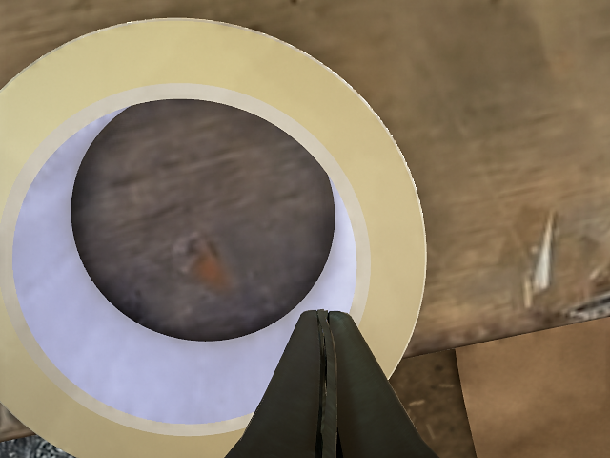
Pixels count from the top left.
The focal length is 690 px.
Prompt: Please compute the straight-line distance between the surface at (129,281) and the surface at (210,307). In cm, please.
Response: 2.5

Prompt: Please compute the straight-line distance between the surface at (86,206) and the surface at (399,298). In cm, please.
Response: 9.6

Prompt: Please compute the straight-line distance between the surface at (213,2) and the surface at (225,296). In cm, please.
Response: 8.4

